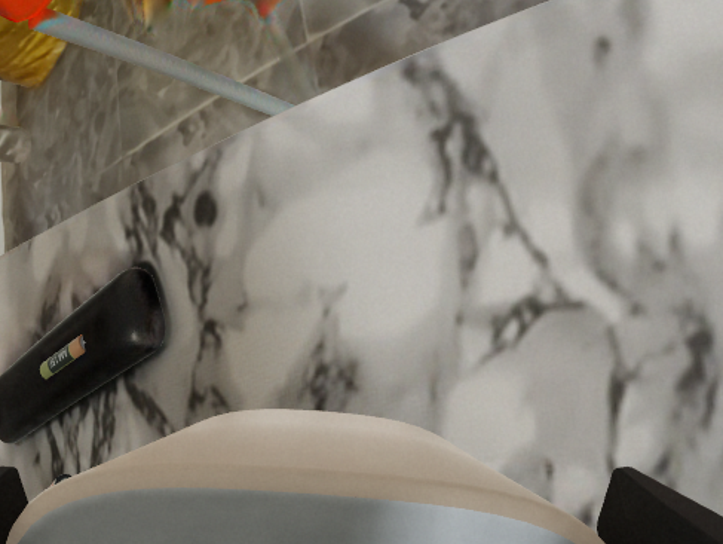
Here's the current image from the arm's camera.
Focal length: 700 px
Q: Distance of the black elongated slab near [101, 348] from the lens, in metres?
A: 0.296 metres
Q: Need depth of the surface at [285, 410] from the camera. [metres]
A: 0.153 metres
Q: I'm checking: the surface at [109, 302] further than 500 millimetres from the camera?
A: no
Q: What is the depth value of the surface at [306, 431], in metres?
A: 0.124 metres
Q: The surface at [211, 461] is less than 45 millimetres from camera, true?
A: no
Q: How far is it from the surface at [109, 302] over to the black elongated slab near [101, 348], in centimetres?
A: 2.1 centimetres
